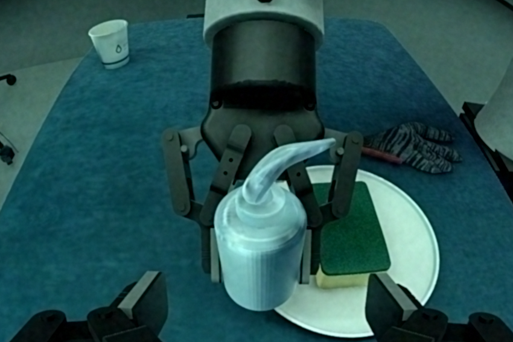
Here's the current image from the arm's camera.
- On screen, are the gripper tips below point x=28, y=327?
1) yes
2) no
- 2)
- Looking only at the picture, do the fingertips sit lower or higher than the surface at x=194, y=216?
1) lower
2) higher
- 1)
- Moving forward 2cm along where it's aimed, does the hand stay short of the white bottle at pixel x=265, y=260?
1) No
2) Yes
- 2)
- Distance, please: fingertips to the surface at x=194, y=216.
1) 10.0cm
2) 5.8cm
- 1)
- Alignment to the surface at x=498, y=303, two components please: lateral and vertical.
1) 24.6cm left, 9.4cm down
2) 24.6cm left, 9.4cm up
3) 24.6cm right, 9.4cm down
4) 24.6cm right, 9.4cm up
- 3)
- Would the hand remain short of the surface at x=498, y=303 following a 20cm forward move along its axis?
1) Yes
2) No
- 2)
